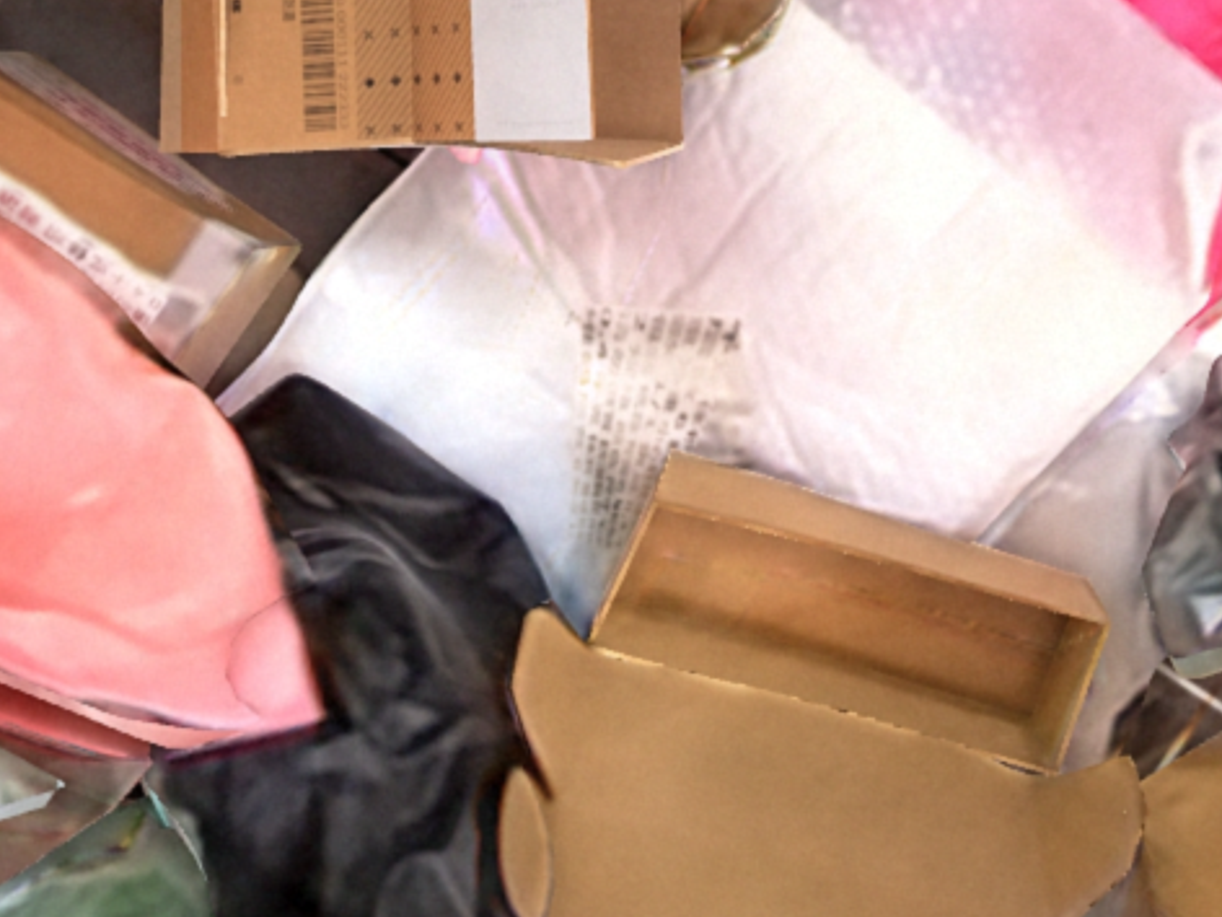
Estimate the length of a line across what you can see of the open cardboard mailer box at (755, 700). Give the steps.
Real size ≈ 22.1 cm
Edges: (513, 700), (1084, 700)
Apparent size = 1084 - 513 = 571 px
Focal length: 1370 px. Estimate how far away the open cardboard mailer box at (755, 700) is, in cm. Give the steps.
Depth = focal length · real size / apparent size = 1370 · 22.1 / 571 = 53.0 cm
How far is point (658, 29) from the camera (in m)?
0.52
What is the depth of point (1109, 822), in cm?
49.5
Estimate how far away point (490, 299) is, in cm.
56.7
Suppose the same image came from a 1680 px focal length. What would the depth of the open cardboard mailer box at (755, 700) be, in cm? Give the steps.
Depth = focal length · real size / apparent size = 1680 · 22.1 / 571 = 65.0 cm
